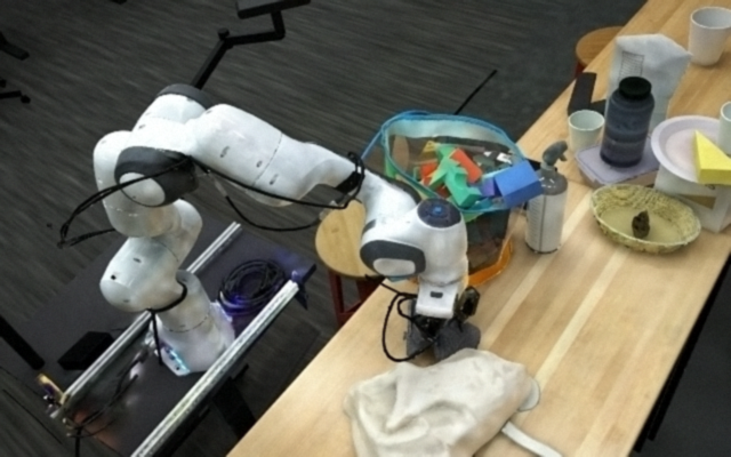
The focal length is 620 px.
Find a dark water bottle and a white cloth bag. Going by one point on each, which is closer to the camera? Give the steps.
Dark water bottle: at (619, 125), depth ≈ 139.5 cm
White cloth bag: at (472, 393), depth ≈ 108.1 cm
Comparison: 108.1 < 139.5
Answer: white cloth bag
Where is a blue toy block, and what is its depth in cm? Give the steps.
Position in the image: (514, 179)
Opposite edges: (500, 192), (536, 175)
Span in the image = √((536 − 500)² + (192 − 175)²) = 40 px
Physical span ≈ 7.4 cm
Distance from the camera = focal length × physical span ÷ span in the image = 620 × 7.4 ÷ 40 = 114.7 cm
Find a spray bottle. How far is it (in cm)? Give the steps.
Position in the image: (537, 233)
Opposite edges: (526, 209), (564, 214)
Span in the image = √((564 − 526)² + (214 − 209)²) = 38 px
Physical span ≈ 7.9 cm
Distance from the camera = focal length × physical span ÷ span in the image = 620 × 7.9 ÷ 38 = 128.9 cm
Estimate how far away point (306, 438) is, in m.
1.181
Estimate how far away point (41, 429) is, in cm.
244.1
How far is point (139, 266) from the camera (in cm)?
113.8
